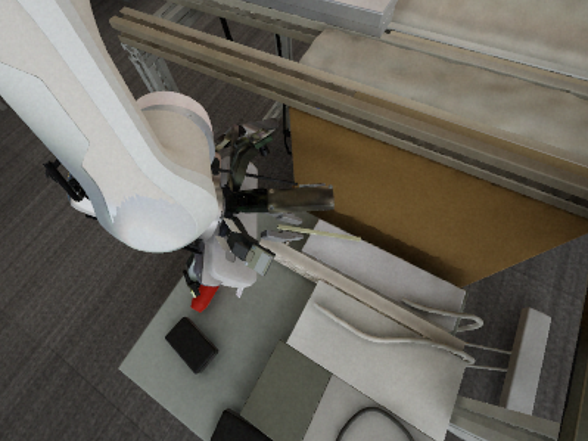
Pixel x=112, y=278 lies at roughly 1.088m from the camera.
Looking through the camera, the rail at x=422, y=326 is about 0.520m away.
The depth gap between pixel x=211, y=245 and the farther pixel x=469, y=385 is 0.523m.
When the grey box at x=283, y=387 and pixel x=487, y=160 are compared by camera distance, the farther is the grey box at x=283, y=387.
